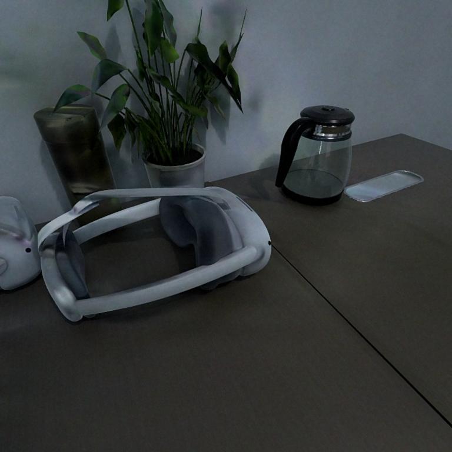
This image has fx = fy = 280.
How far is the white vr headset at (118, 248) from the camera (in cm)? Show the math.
Physical span: about 27.9 cm
Edge pixels: (41, 267), (258, 216)
Apparent span = sqrt((258 - 41)^2 + (267 - 216)^2) = 223 px
Depth = focal length * physical span / apparent span = 280 * 27.9 / 223 = 35.0 cm
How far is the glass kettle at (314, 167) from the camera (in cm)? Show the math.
Physical span: about 18.7 cm
Edge pixels: (308, 205), (324, 105)
Apparent span = sqrt((324 - 308)^2 + (205 - 105)^2) = 101 px
Depth = focal length * physical span / apparent span = 280 * 18.7 / 101 = 51.8 cm
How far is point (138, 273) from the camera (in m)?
0.422
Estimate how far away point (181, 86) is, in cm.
51.2
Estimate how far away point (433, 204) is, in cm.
57.2
